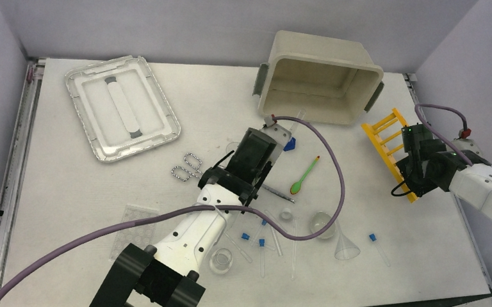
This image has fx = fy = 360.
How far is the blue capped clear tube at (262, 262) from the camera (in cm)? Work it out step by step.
True size ~ 7.6 cm
Edge pixels: (262, 243), (262, 278)
Size in the image = 278 - 243 = 35 px
Distance from the camera = focal length * true size / size in the image = 360 * 7.6 / 35 = 78.2 cm
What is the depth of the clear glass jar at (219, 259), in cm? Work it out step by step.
True size ~ 4.5 cm
Edge pixels: (213, 253), (228, 268)
Size in the image = sqrt((228 - 213)**2 + (268 - 253)**2) = 21 px
Distance from the camera = focal length * true size / size in the image = 360 * 4.5 / 21 = 77.1 cm
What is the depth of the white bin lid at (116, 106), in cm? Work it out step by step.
True size ~ 22.3 cm
Edge pixels: (81, 121), (161, 89)
Size in the image = sqrt((161 - 81)**2 + (121 - 89)**2) = 86 px
Distance from the camera = focal length * true size / size in the image = 360 * 22.3 / 86 = 93.3 cm
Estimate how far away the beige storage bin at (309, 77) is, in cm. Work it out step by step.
True size ~ 34.2 cm
Edge pixels: (258, 71), (382, 90)
Size in the image = sqrt((382 - 258)**2 + (90 - 71)**2) = 125 px
Distance from the camera = focal length * true size / size in the image = 360 * 34.2 / 125 = 98.5 cm
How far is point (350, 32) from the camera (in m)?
1.03
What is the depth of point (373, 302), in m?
0.83
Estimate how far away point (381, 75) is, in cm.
90.6
